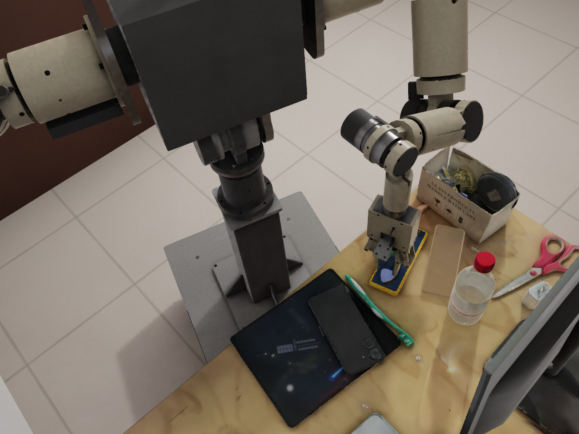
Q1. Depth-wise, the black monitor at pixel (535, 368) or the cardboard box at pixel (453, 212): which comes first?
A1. the black monitor

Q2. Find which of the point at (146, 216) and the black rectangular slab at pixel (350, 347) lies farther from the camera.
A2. the point at (146, 216)

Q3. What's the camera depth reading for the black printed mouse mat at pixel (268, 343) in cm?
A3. approx. 105.9 centimetres

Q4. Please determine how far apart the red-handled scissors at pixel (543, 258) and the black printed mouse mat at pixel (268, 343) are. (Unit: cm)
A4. approx. 57.6 centimetres

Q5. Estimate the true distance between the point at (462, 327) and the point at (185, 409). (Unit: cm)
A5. approx. 53.9 centimetres

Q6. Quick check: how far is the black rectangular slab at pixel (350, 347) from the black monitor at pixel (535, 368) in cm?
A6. approx. 38.4 centimetres

